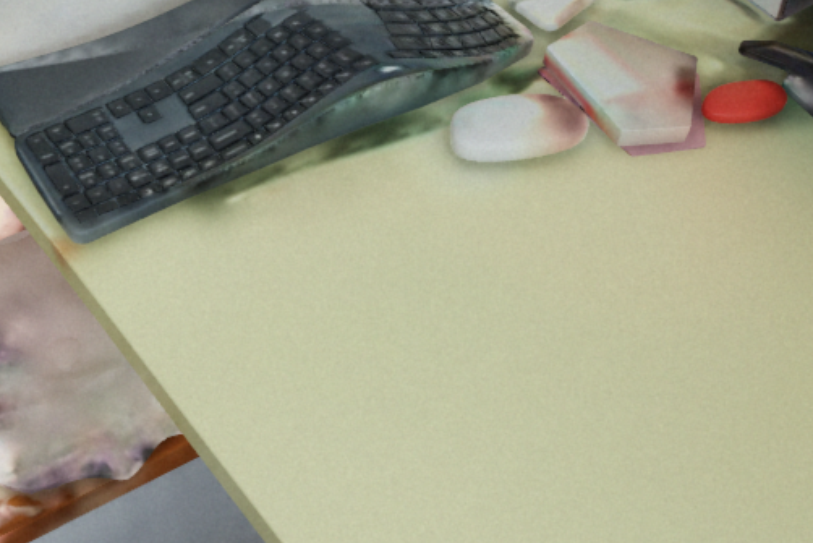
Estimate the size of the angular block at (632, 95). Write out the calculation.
True size ≈ 13.8 cm
Endpoints: (544, 65), (704, 120)
Size in pixels = sqrt((704 - 544)^2 + (120 - 65)^2) = 169 px
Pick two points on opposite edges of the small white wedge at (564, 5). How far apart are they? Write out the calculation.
True size ≈ 7.3 cm
Endpoints: (515, 10), (594, 3)
Size in pixels = sqrt((594 - 515)^2 + (10 - 3)^2) = 79 px
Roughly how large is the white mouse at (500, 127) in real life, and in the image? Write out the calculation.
True size ≈ 11.2 cm
Endpoints: (450, 133), (587, 119)
Size in pixels = sqrt((587 - 450)^2 + (133 - 119)^2) = 138 px
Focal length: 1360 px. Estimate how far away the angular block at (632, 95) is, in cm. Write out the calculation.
Distance = focal length * true size / size in pixels = 1360 * 13.8 / 169 = 111.1 cm
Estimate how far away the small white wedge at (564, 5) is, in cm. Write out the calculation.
Distance = focal length * true size / size in pixels = 1360 * 7.3 / 79 = 125.7 cm
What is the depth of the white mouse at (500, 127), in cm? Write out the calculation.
Distance = focal length * true size / size in pixels = 1360 * 11.2 / 138 = 110.4 cm
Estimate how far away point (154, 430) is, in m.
1.32
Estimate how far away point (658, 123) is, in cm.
109.5
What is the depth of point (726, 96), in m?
1.12
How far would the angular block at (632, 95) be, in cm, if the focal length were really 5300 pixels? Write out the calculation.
Distance = focal length * true size / size in pixels = 5300 * 13.8 / 169 = 432.8 cm
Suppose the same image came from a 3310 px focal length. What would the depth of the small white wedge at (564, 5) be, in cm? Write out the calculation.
Distance = focal length * true size / size in pixels = 3310 * 7.3 / 79 = 305.9 cm
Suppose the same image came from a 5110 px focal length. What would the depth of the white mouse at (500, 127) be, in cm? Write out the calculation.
Distance = focal length * true size / size in pixels = 5110 * 11.2 / 138 = 414.7 cm
